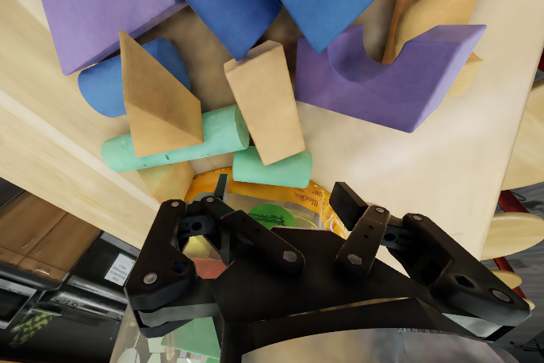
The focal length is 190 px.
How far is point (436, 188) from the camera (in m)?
0.22
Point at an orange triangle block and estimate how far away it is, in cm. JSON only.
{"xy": [168, 114], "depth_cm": 12.0}
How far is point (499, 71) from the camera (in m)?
0.14
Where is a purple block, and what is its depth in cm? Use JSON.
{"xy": [392, 94], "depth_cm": 9.5}
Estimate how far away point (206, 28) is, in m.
0.14
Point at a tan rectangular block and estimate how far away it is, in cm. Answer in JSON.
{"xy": [266, 90], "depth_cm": 12.8}
